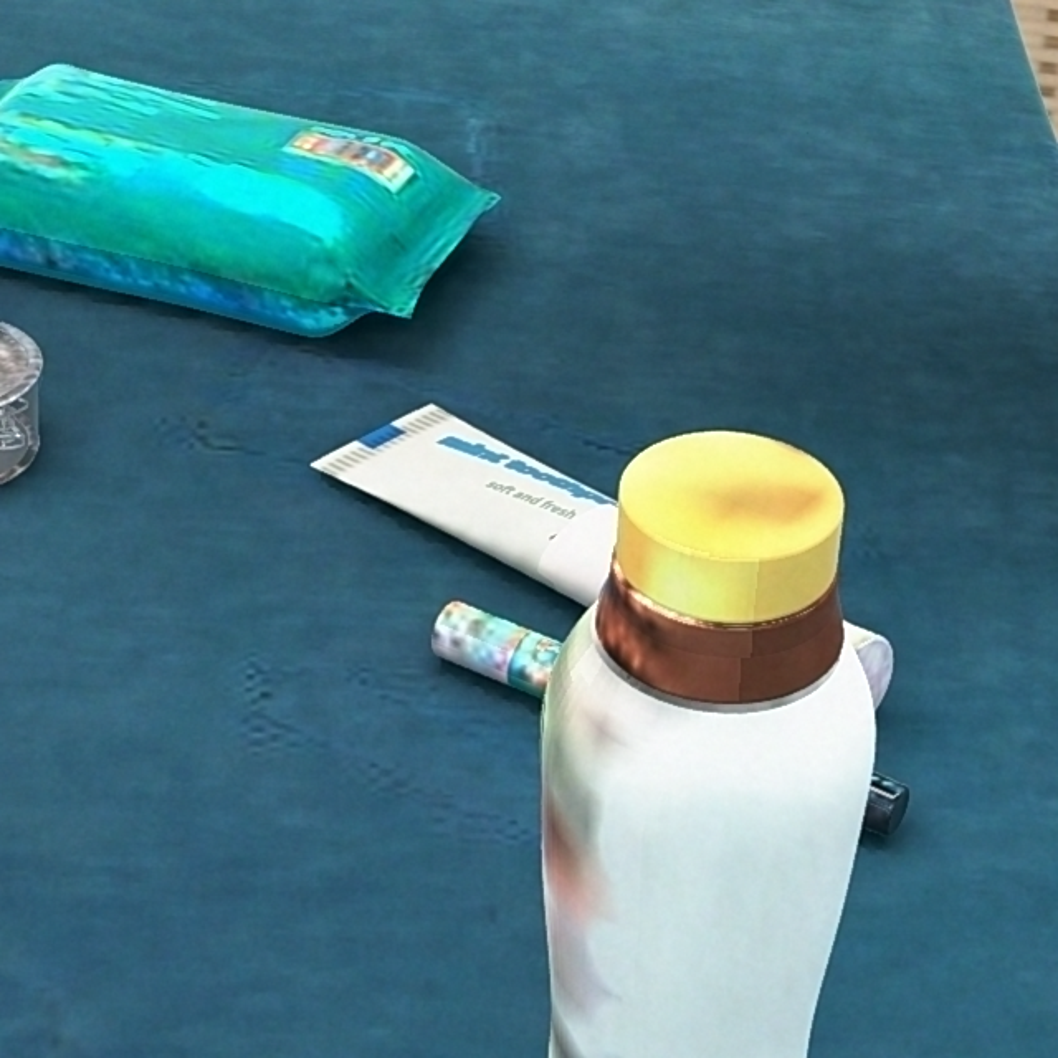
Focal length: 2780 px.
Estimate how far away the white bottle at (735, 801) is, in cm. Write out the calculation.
Real span ≈ 6.2 cm
Opposite edges: (540, 801), (865, 801)
Span in the image = 865 − 540 = 325 px
Distance = focal length × real span / span in the image = 2780 × 6.2 / 325 = 53.0 cm
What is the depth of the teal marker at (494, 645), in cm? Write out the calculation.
Real span ≈ 1.6 cm
Opposite edges: (483, 674), (505, 621)
Span in the image = √((505 − 483)² + (674 − 621)²) = 57 px
Distance = focal length × real span / span in the image = 2780 × 1.6 / 57 = 78.0 cm
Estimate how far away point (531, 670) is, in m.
0.78
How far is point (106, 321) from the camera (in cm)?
94.2
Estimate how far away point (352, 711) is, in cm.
77.7
